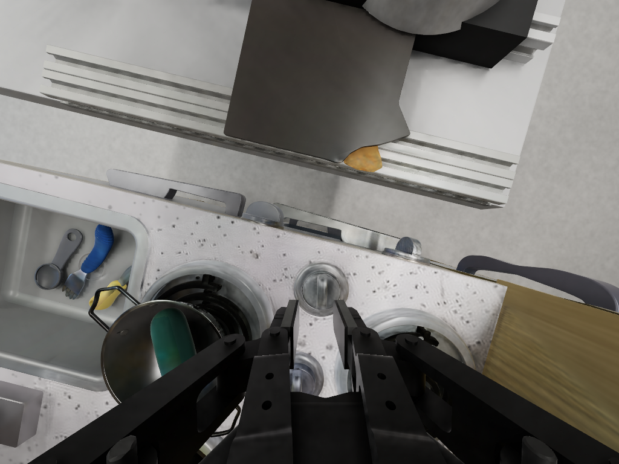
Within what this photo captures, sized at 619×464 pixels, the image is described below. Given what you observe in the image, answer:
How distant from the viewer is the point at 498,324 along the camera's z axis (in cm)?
18.1

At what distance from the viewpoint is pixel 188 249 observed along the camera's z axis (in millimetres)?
186

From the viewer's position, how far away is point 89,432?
1.77 inches

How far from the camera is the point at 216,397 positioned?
0.246ft

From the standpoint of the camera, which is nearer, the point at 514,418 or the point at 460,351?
the point at 514,418

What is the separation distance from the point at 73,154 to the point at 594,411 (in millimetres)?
1440

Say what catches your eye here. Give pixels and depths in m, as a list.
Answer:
- stove knob (321, 283): 0.165 m
- grey spoon (49, 275): 0.254 m
- blue handled utensil (78, 280): 0.250 m
- control knob (406, 251): 0.230 m

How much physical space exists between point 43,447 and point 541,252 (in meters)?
1.39

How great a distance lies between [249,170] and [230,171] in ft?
0.28

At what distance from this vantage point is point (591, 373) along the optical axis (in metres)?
0.12

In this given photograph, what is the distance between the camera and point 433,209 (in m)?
0.77

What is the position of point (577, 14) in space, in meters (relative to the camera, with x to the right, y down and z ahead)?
(1.058, -0.860, 0.730)

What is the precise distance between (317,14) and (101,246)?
0.35 metres

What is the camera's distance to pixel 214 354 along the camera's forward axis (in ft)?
0.24

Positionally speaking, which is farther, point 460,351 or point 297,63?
point 460,351

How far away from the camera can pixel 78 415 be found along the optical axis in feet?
0.64

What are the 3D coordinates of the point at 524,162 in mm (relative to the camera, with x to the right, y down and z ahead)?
(882, -284, 759)

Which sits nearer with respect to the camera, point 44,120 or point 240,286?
point 240,286
